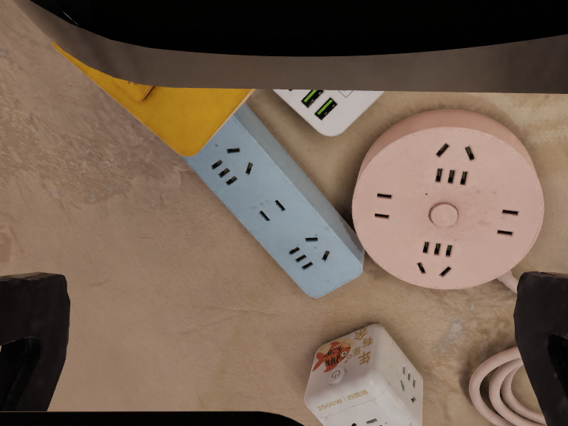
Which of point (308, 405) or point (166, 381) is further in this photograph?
point (166, 381)

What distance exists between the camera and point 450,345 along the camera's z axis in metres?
0.387

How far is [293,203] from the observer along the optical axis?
328 mm

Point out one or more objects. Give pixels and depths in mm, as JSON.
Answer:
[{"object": "light blue power strip", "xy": [253, 169], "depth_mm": 323}, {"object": "pink round power strip", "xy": [460, 216], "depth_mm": 306}]

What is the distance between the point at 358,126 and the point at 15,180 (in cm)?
24.9

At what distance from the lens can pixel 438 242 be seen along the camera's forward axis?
1.040 feet

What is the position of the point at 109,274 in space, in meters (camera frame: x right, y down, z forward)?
(-0.132, 0.047, 0.428)

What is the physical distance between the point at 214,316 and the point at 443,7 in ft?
1.365

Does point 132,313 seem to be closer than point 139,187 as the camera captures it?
No

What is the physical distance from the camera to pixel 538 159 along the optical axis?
0.312 meters

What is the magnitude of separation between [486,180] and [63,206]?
0.942 ft

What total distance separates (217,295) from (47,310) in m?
0.315

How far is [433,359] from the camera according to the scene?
39.6 centimetres

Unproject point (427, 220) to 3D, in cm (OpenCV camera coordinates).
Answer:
(7.9, 0.4, 31.2)

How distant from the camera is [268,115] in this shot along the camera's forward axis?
336 millimetres

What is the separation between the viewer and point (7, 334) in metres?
0.088

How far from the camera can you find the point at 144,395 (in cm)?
48.7

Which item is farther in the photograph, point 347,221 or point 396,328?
point 396,328
